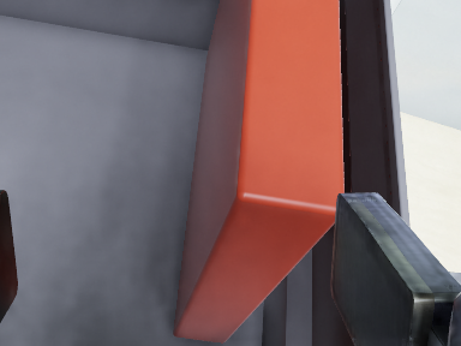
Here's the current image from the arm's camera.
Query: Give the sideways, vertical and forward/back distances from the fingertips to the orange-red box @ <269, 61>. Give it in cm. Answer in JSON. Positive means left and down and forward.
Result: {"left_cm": -3.4, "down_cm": -1.7, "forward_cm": 12.7}
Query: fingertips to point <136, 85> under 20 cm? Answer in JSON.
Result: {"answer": false}
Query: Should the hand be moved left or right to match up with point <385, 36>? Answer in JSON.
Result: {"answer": "right"}
